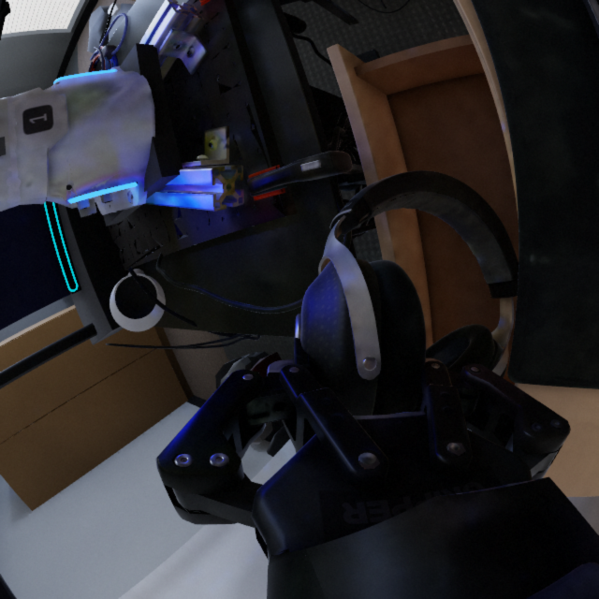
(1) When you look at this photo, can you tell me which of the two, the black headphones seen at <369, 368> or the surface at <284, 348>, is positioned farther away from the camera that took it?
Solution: surface at <284, 348>
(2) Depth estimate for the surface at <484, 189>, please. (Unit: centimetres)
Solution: 26.8
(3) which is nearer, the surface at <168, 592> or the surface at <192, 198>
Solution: surface at <192, 198>
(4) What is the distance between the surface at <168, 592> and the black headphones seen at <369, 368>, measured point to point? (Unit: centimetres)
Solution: 73.4
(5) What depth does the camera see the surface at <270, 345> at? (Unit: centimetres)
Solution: 155.6
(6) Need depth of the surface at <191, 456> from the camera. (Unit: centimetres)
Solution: 6.9
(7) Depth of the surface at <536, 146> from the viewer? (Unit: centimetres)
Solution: 11.7
